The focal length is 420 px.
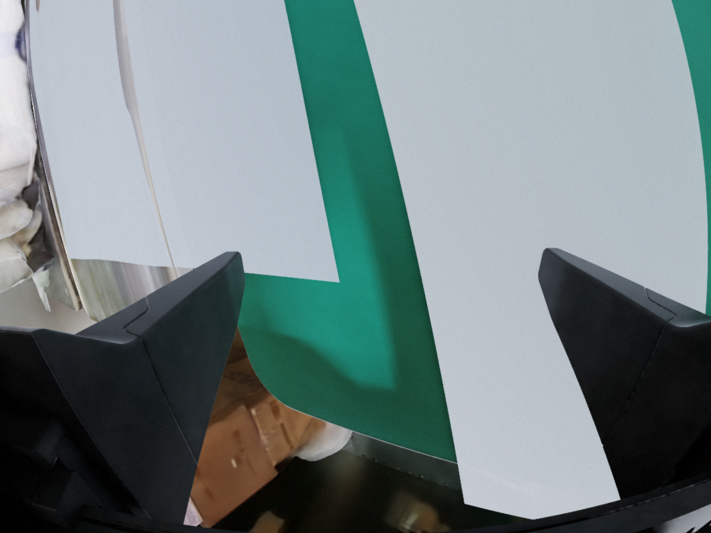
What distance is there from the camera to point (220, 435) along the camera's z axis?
44.51 inches

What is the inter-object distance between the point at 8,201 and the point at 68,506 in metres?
0.70

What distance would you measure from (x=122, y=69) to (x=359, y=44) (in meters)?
0.21

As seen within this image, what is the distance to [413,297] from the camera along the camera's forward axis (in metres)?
0.15

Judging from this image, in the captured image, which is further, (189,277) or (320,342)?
(320,342)

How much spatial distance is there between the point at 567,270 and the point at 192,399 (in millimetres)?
95

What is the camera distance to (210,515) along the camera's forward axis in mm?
1078

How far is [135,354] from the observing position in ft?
0.20

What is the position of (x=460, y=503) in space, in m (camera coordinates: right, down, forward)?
(0.360, 0.821, 1.247)

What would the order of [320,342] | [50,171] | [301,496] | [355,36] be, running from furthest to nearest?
[301,496], [50,171], [320,342], [355,36]

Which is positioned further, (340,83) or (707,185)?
(340,83)

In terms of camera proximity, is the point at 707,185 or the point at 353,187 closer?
the point at 707,185

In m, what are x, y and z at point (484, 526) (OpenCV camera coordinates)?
(0.415, 0.845, 1.126)

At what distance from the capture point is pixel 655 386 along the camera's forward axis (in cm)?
6.5

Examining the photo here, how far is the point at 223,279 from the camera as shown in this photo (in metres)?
0.10

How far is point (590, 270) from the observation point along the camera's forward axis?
3.59 inches

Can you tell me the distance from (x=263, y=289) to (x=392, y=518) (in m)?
1.35

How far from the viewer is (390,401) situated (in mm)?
184

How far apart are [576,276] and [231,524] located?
1640 millimetres

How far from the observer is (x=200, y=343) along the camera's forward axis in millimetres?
86

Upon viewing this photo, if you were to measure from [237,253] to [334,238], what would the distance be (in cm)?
6.5

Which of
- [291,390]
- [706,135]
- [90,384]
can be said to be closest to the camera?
[90,384]

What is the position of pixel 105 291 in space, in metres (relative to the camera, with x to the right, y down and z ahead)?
(-0.289, 0.027, 0.420)
